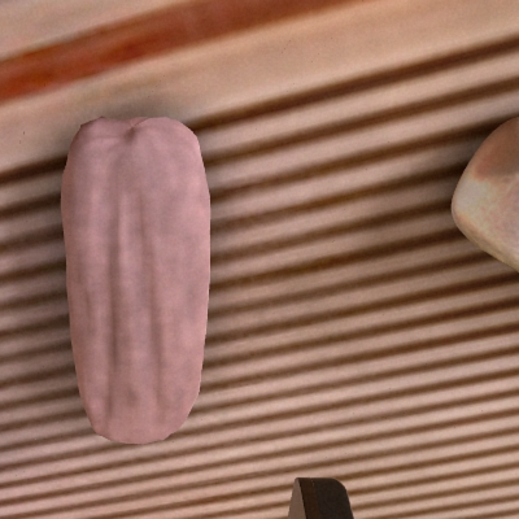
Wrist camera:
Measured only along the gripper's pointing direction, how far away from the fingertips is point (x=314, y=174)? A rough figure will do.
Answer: 6 cm
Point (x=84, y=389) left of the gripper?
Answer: yes
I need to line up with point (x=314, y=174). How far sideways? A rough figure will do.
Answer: right by 4 cm
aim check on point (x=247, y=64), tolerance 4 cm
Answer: no
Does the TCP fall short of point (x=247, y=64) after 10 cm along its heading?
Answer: no
